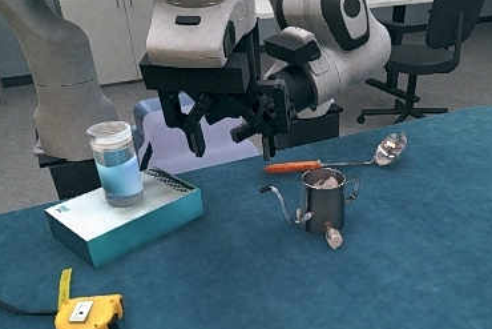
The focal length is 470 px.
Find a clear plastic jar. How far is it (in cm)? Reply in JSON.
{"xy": [108, 157], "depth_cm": 63.1}
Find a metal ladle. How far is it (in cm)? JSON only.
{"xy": [390, 145], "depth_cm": 92.6}
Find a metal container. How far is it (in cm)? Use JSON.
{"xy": [327, 207], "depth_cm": 67.6}
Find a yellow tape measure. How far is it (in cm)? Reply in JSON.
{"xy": [72, 320], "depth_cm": 50.8}
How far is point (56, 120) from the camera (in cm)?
87.8
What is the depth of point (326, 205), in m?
0.675
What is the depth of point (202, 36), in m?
0.383
